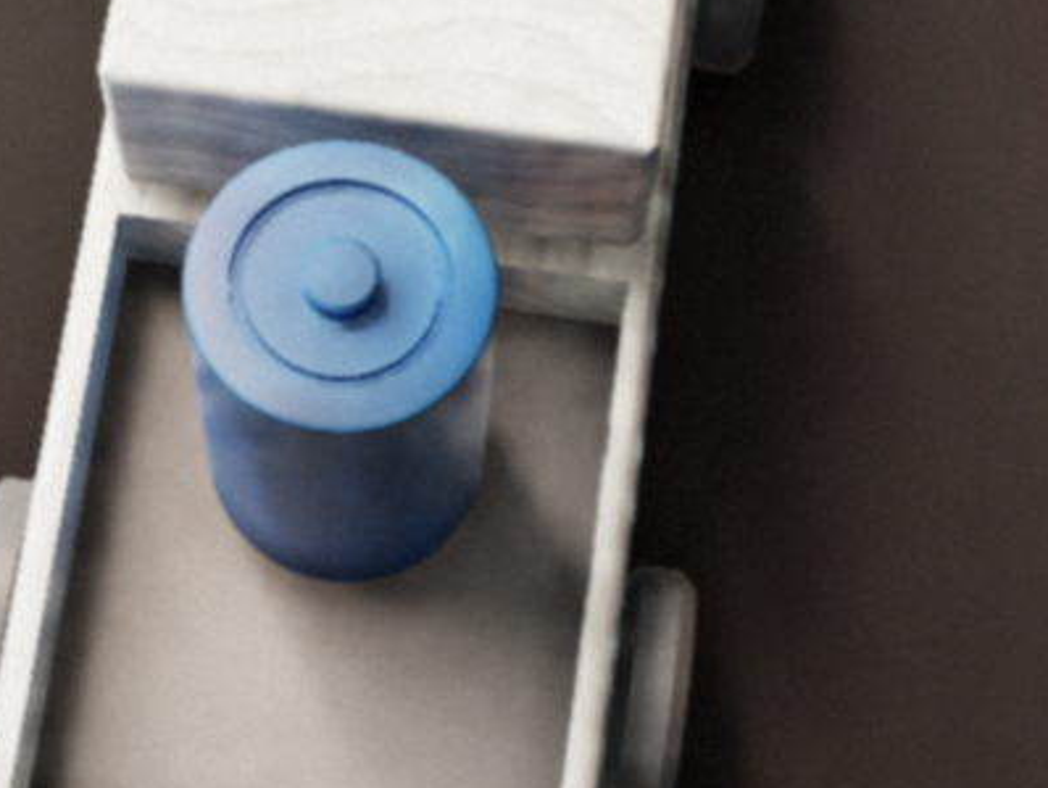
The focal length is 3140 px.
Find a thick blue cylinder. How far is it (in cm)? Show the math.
Position in the image: (369, 322)
Opposite edges: (192, 361), (492, 361)
Apparent size = 492 - 192 = 300 px
Actual size: about 3.1 cm
Distance from the camera = focal length * actual size / apparent size = 3140 * 3.1 / 300 = 32.4 cm
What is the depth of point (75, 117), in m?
0.44
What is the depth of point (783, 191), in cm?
43.5
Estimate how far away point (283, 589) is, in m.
0.38
